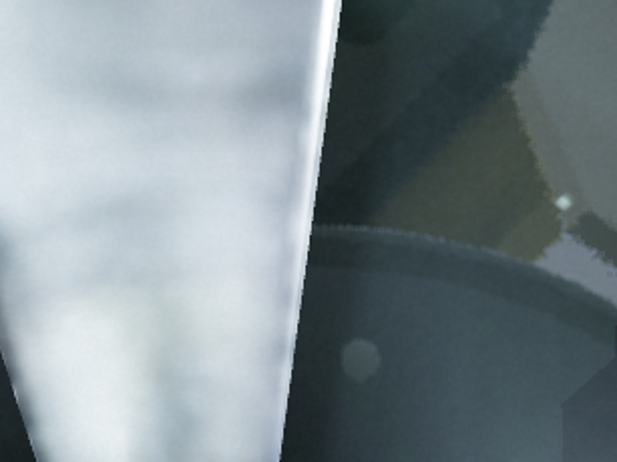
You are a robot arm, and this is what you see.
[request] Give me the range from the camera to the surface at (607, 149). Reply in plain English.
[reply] The scene depth at the surface at (607, 149) is 8.4 inches.
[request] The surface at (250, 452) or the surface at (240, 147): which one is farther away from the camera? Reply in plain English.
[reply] Ranking the surface at (250, 452) and the surface at (240, 147) by depth, the farther comes out as the surface at (250, 452).
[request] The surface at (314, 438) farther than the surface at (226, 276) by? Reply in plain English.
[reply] Relative to the surface at (226, 276), the surface at (314, 438) is further back by 5.4 inches.
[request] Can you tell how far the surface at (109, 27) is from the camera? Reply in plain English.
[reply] The camera's distance to the surface at (109, 27) comes out to 3.2 inches.
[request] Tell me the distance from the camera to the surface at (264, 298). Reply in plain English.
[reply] The distance between the lens and the surface at (264, 298) is 4.0 inches.
